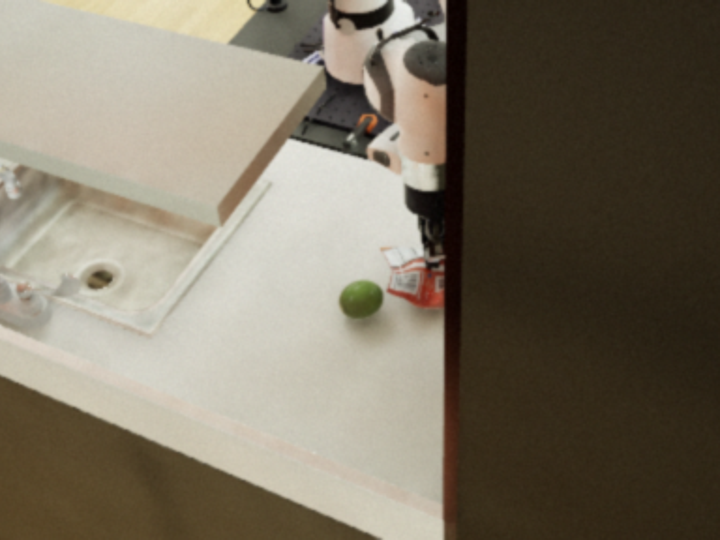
Input: I'd like the distance from the camera to the point at x=623, y=454. (Unit: mm)
Output: 850 millimeters
Input: What's the camera depth reading for the faucet handle at x=70, y=285? (Unit: mm)
Output: 1385 millimeters
Input: Tell me the distance from the viewpoint to the green lime at x=357, y=297. (Unit: mm)
Output: 1387 millimeters
Input: How far away from the viewer does the point at x=195, y=518 sit? (Unit: mm)
Output: 1426 millimeters
Input: Would you say the point at x=497, y=267 lies more than 2000 millimeters from where the camera is?
Output: no
